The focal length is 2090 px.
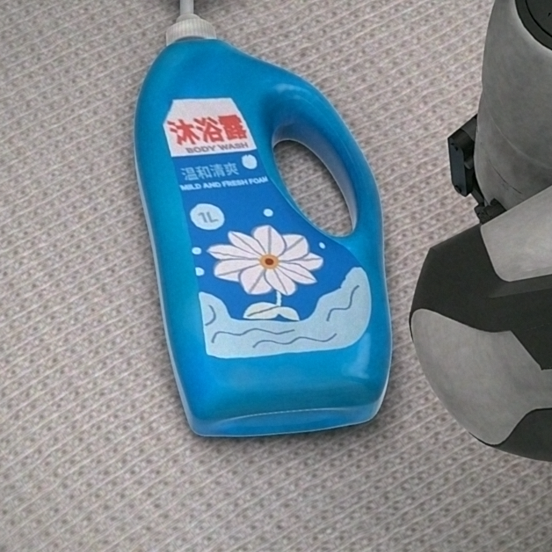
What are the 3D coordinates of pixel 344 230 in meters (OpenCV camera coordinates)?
(0.041, -0.027, 1.242)

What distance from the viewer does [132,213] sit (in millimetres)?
1241

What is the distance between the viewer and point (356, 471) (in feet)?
3.87

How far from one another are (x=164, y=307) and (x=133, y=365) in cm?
5.2

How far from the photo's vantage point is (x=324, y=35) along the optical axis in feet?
4.26

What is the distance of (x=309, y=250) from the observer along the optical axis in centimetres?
116.5

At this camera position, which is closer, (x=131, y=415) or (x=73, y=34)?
(x=131, y=415)

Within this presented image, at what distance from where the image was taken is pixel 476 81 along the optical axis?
1288mm

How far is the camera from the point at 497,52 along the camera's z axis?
86.0 centimetres

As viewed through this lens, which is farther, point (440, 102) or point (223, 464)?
point (440, 102)

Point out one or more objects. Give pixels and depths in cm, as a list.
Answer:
- blue pump bottle (311, 347): 114.1 cm

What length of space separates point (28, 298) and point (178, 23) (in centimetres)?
18.8

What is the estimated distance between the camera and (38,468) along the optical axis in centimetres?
117.2

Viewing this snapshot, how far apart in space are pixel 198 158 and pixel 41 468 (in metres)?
0.20

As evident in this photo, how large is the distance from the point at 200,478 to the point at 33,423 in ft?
0.33

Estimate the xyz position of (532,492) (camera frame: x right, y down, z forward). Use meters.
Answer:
(0.144, 0.122, 1.177)

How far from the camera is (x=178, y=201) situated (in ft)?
3.86
